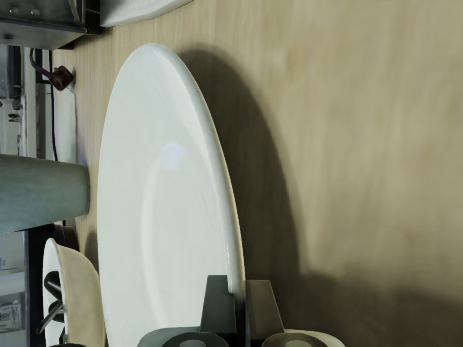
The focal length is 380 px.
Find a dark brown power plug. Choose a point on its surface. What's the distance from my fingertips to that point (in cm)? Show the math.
Where the fingertips would meet: at (239, 313), depth ~ 10.6 cm
Dark brown power plug: at (61, 77), depth ~ 44.8 cm
Forward = object depth - fingertip depth = 44.8 - 10.6 = 34.2 cm
Right of the fingertips ~ -20.3 cm
Down from the fingertips ~ -15.3 cm
Straight-line distance = sqrt(forward**2 + right**2 + down**2) = sqrt(34.2**2 + (-20.3)**2 + (-15.3)**2) = 42.6 cm
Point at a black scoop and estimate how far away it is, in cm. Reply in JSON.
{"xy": [52, 286], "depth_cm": 32.8}
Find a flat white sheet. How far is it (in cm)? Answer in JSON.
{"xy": [68, 139], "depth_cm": 50.0}
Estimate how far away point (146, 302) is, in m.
0.205
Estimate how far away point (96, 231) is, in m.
0.359
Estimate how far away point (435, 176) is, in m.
0.070
